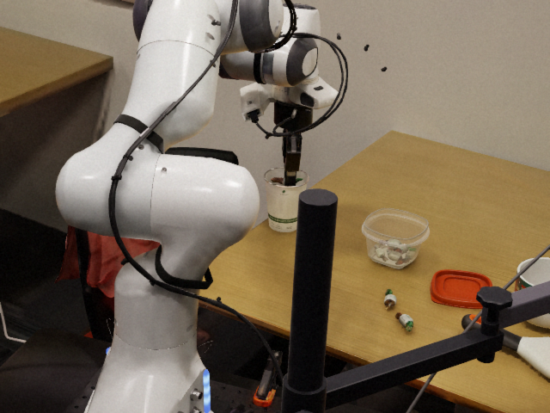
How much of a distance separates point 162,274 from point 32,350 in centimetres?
46.1

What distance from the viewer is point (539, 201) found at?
233.1 cm

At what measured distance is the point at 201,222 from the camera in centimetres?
132.1

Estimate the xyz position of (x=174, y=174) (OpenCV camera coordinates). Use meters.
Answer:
(-0.123, -0.039, 1.324)

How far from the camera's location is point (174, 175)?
132.3cm

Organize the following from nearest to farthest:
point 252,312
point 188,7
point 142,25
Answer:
point 188,7 → point 142,25 → point 252,312

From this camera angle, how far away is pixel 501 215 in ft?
7.432

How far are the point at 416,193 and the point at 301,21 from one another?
56.4 centimetres

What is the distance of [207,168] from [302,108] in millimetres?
725

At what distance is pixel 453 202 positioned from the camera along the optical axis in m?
2.309

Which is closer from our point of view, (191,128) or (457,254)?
(191,128)

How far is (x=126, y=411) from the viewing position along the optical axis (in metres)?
1.393

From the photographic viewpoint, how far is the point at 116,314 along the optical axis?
55.92 inches

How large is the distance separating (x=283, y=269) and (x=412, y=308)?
10.12 inches

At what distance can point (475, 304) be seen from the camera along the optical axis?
1.929 meters

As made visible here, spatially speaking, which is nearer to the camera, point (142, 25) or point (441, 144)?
point (142, 25)

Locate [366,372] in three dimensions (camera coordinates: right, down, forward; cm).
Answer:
(8.3, 15.1, 98.8)
